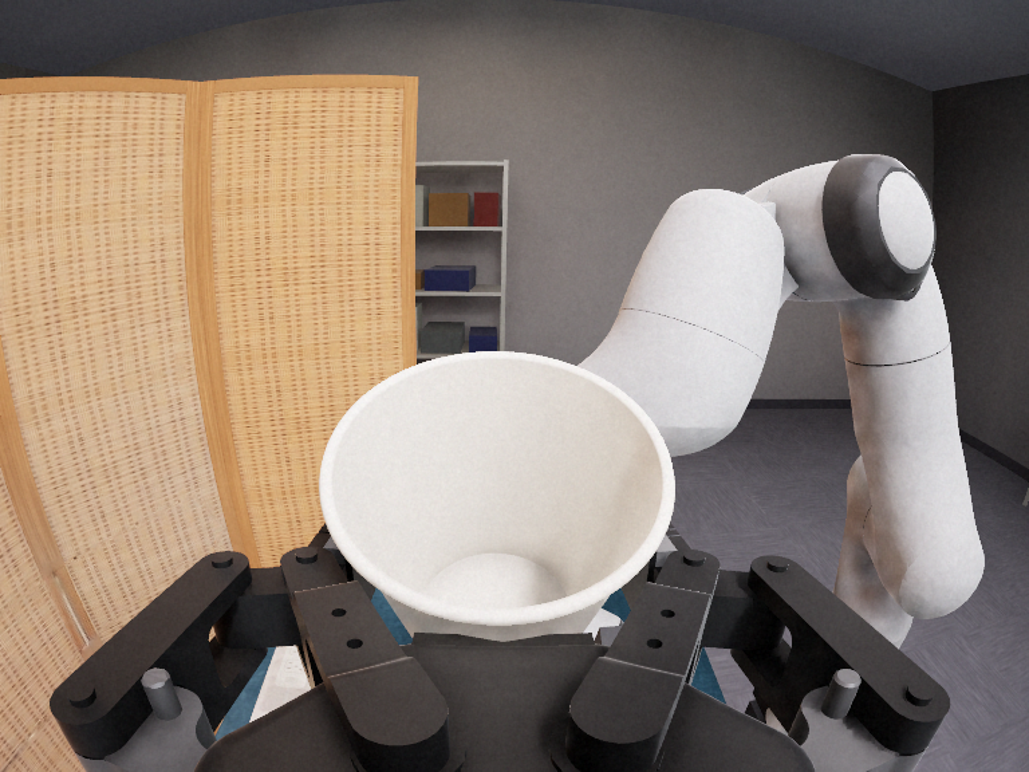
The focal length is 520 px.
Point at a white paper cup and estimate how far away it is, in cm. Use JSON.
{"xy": [509, 518], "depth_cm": 16.5}
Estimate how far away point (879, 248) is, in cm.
26.4
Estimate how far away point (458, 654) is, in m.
0.075
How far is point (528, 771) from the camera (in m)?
0.051
